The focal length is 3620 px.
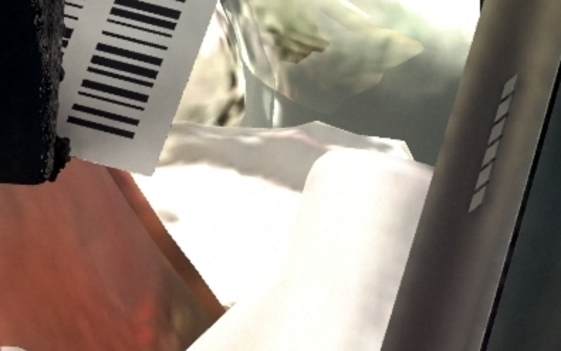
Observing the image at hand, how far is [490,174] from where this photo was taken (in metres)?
0.586

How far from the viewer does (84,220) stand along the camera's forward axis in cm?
104.2

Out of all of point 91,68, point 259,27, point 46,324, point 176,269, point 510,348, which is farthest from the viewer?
point 259,27

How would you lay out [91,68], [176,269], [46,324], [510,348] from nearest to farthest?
1. [510,348]
2. [91,68]
3. [176,269]
4. [46,324]

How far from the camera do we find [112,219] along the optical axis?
3.345 feet

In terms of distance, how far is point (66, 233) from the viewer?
3.489 ft

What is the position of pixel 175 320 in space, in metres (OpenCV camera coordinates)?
(-0.029, 0.040, 1.005)

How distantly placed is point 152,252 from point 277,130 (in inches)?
6.53

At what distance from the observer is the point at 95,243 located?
103.9cm

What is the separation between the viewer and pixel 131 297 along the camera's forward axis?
1.026 m

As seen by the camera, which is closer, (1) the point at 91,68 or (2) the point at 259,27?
(1) the point at 91,68

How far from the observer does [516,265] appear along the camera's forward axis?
55.4cm

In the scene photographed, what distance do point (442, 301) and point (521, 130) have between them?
0.032 m

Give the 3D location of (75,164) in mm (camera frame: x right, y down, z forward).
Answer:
(-59, -3, 1035)

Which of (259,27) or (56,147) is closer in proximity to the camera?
(56,147)

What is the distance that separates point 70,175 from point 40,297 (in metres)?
0.071

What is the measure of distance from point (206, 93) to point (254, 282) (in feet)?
0.294

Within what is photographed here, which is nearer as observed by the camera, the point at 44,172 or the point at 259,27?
the point at 44,172

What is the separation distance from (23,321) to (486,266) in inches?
22.32

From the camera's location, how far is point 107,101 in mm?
578

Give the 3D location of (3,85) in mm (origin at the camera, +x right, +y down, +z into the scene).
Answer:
(-42, -14, 549)

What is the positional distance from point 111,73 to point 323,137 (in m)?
0.571

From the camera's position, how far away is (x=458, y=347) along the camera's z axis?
556 mm
